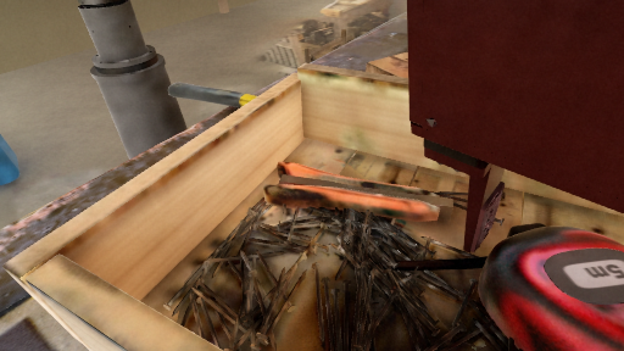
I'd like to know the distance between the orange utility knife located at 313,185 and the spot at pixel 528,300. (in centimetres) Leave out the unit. 15.1
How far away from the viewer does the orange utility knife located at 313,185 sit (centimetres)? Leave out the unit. 25.5
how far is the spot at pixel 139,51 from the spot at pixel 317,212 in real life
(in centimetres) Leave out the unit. 69.5
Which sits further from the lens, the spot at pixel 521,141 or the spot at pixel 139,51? spot at pixel 139,51
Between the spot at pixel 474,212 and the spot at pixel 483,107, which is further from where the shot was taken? spot at pixel 474,212
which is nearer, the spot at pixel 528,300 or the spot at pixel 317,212 spot at pixel 528,300
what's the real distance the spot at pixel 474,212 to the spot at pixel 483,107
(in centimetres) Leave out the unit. 7.3
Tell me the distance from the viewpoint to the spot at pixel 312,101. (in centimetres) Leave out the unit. 30.1
